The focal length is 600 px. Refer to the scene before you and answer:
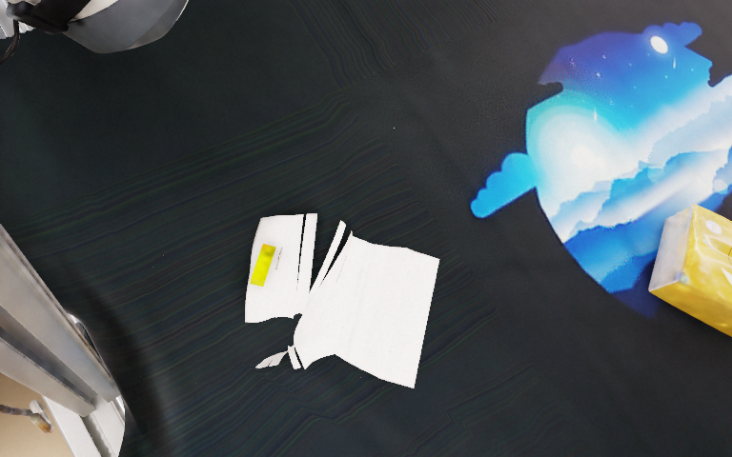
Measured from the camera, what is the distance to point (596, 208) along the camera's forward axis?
2.019 feet

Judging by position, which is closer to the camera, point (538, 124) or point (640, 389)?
point (640, 389)

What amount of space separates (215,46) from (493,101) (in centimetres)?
28.7

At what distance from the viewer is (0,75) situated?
0.512 meters

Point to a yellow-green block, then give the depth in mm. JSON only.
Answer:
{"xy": [266, 258], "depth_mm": 497}

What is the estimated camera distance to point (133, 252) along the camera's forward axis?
48.8 centimetres

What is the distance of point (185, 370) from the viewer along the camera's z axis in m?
0.466

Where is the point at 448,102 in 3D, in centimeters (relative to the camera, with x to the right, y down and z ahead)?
(8.5, -13.0, 61.7)

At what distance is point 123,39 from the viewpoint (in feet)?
1.069

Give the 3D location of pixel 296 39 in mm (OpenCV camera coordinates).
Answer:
(-69, -190, 600)

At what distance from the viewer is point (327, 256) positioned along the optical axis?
0.512 metres

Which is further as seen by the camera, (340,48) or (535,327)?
(340,48)

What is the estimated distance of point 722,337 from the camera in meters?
0.597

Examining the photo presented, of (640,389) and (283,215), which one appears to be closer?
(283,215)

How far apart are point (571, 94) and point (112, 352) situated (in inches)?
20.74

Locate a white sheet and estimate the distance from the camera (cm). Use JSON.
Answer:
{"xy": [363, 308], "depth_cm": 51.5}

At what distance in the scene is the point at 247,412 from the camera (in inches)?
18.35

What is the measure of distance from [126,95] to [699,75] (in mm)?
647

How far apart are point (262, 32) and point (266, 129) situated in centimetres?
10.8
